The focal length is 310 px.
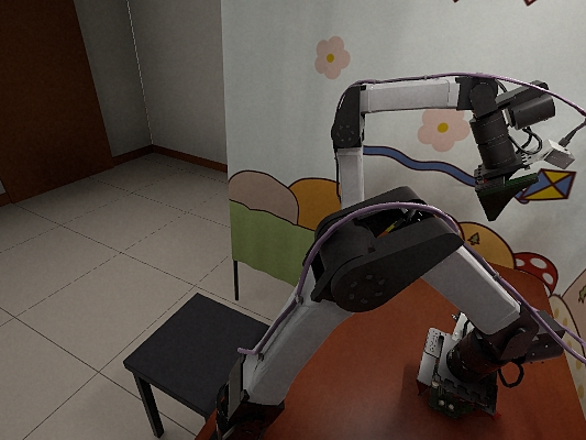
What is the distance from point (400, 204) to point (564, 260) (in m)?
0.828

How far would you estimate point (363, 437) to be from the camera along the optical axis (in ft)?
1.714

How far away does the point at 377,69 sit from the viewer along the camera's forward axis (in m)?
0.870

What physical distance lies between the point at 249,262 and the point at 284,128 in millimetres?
690

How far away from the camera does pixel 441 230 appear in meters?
0.270

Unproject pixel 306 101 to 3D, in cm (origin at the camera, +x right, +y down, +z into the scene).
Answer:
(4.3, -38.3, 101.0)

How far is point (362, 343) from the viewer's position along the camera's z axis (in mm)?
678

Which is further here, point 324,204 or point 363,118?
point 324,204

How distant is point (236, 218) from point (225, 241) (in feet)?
2.761

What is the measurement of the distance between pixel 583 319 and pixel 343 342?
1.652ft

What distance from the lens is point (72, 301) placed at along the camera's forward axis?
1654mm

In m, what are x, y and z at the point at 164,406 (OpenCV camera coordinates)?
(-0.509, 0.738, 1.243)

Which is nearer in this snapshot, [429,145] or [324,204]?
[429,145]

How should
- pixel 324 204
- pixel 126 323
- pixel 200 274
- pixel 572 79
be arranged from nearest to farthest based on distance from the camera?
1. pixel 572 79
2. pixel 324 204
3. pixel 126 323
4. pixel 200 274

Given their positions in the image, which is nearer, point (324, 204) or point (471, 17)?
point (471, 17)

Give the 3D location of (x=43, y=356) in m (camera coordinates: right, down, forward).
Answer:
(-1.098, 0.602, 1.386)

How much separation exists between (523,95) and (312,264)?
0.521 m

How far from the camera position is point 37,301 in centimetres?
164.0

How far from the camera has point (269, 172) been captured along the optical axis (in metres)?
1.193

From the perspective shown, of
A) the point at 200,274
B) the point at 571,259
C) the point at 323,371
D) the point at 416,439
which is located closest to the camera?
the point at 416,439

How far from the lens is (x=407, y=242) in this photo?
0.895 ft

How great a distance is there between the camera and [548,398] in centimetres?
59.9

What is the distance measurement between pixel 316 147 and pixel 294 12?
391 mm
